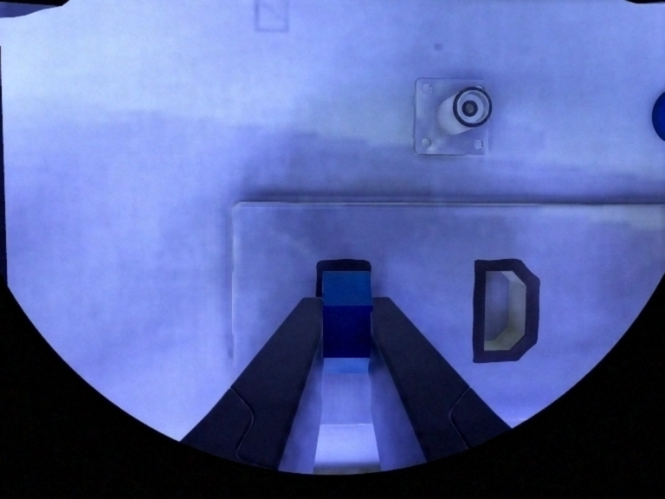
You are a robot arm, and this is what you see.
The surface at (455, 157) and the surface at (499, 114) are 1.4 centimeters apart.
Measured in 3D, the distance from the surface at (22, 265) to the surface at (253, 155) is 5.7 centimeters.
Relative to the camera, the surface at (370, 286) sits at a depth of 12.4 centimeters.
